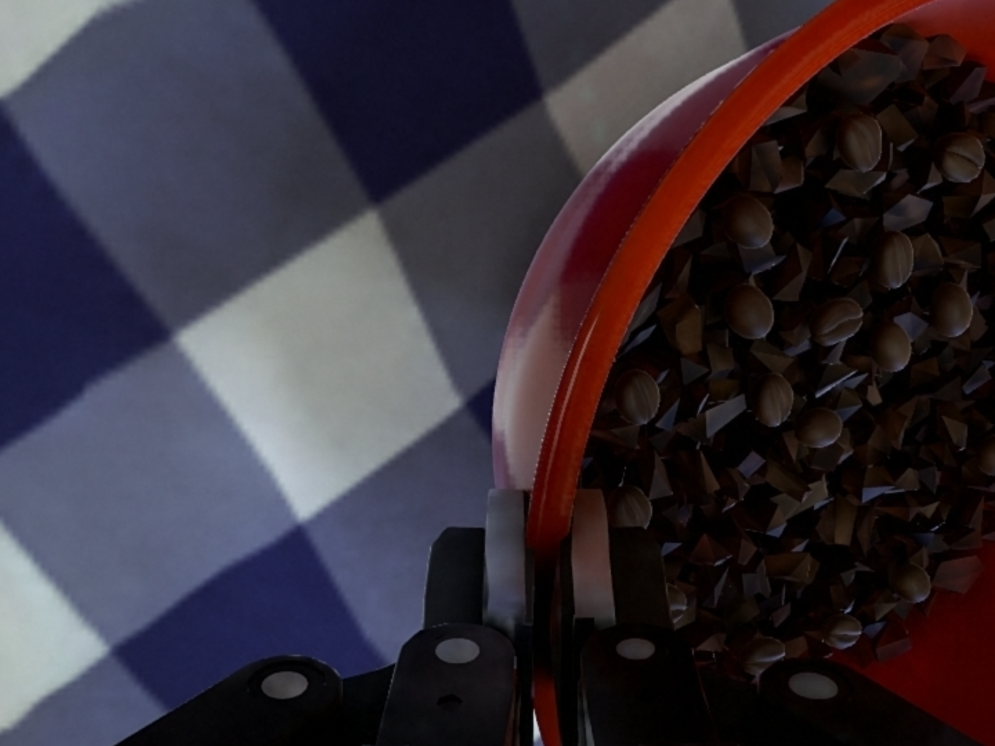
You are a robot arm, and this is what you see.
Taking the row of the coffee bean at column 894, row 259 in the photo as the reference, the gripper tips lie below it.
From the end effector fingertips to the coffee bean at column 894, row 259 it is 7.8 cm.
